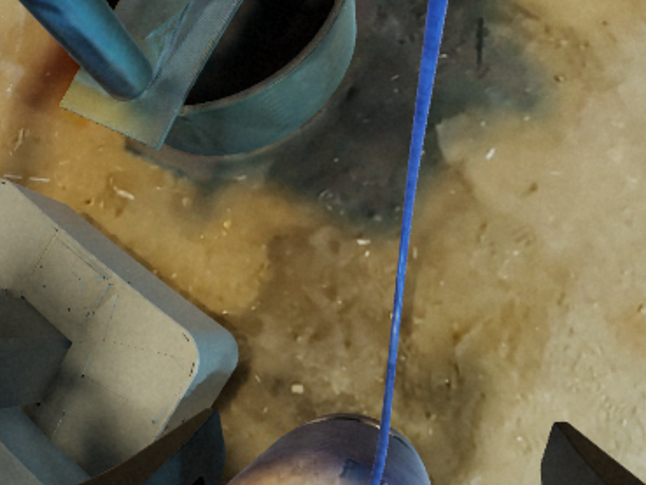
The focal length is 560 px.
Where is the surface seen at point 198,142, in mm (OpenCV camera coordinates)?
(-222, -175, 966)

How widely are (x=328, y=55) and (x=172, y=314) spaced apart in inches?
18.66

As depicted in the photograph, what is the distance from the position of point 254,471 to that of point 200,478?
54.3 centimetres

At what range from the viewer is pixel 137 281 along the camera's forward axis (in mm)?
824

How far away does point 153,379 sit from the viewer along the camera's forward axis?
29.03 inches

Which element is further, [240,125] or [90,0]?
[240,125]

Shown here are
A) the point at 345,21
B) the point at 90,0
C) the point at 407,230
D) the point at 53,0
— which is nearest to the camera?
the point at 53,0

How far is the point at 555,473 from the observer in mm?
96

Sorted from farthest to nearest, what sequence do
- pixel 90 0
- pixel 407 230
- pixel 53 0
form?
pixel 407 230
pixel 90 0
pixel 53 0

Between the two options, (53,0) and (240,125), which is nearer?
(53,0)

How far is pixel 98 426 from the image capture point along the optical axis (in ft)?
2.43

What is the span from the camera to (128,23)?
2.748 feet

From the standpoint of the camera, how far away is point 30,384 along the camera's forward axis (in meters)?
0.71

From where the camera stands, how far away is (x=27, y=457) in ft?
2.18

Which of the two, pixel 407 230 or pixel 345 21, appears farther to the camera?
pixel 345 21

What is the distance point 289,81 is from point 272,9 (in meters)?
0.26

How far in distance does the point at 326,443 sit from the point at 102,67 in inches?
22.80

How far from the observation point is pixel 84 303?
0.77 metres

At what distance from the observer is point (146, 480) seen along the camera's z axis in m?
0.08

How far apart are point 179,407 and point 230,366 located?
0.15 m

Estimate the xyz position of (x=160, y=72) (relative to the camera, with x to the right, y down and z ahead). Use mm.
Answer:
(-258, -262, 822)

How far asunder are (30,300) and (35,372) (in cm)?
13.0

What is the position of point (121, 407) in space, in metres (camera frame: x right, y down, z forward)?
(-0.290, 0.229, 0.738)
